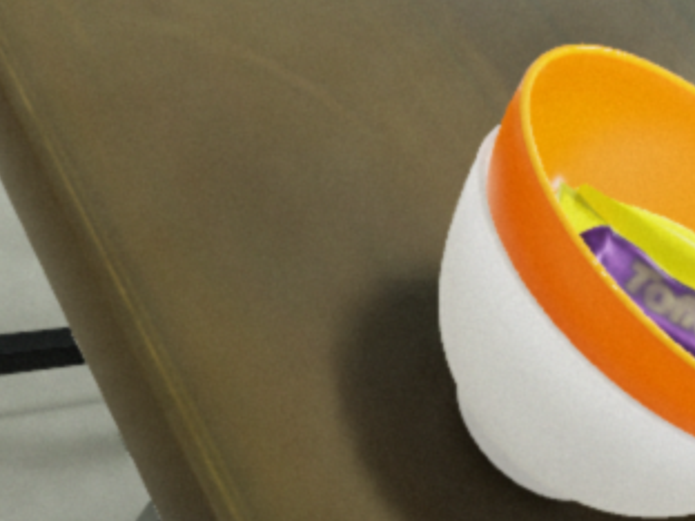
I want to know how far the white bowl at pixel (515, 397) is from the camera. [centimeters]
30 cm.
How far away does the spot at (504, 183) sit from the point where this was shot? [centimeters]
29 cm.
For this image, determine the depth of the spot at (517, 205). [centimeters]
29 cm.
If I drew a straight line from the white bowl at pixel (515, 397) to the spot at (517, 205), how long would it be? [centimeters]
4 cm.
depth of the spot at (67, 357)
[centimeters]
108 cm.
